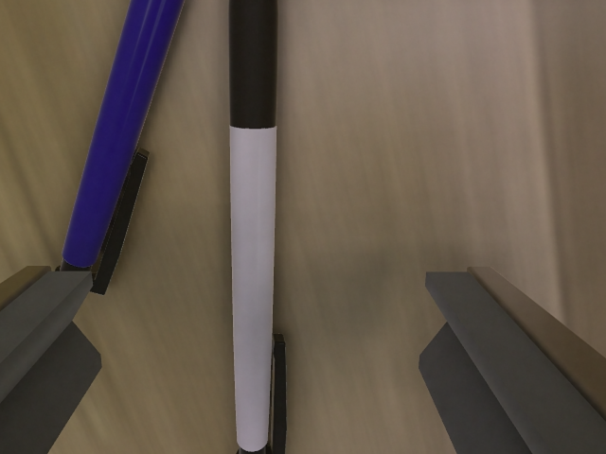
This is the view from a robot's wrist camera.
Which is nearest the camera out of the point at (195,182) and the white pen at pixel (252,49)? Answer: The white pen at pixel (252,49).
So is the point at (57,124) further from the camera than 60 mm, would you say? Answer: yes
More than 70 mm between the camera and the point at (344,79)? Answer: yes
